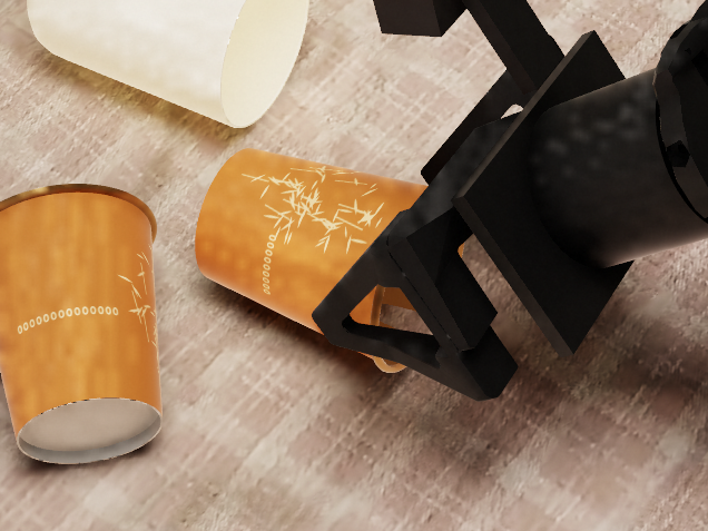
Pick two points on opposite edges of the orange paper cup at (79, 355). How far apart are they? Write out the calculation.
Real span ≈ 10.5 cm
Endpoints: (75, 183), (83, 462)
Apparent span = √((83 − 75)² + (462 − 183)²) = 279 px
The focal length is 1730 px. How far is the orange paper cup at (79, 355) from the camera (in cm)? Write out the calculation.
Distance from the camera = focal length × real span / apparent span = 1730 × 10.5 / 279 = 65.1 cm
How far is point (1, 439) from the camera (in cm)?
66.1
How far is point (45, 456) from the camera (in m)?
0.643
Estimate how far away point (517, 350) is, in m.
0.682
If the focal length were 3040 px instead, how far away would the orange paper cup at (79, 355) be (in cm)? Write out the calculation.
Distance from the camera = focal length × real span / apparent span = 3040 × 10.5 / 279 = 114.4 cm
